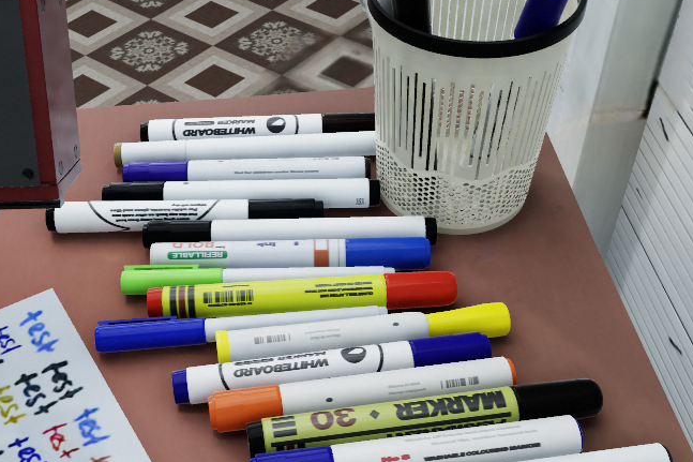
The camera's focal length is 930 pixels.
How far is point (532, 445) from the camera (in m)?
0.38
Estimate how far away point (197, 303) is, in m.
0.44
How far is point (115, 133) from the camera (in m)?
0.56
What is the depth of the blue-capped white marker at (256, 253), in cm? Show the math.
Physical size ≈ 13.8 cm
Opposite edges: (150, 253), (430, 253)
Size in the image = 430 - 150 = 280 px
Depth = focal length * physical size / size in the image = 930 * 13.8 / 280 = 45.8 cm
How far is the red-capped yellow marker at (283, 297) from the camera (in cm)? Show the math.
Physical size ≈ 14.6 cm
Opposite edges: (146, 305), (457, 287)
Size in the image = sqrt((457 - 146)^2 + (305 - 287)^2) = 312 px
Depth = focal length * physical size / size in the image = 930 * 14.6 / 312 = 43.5 cm
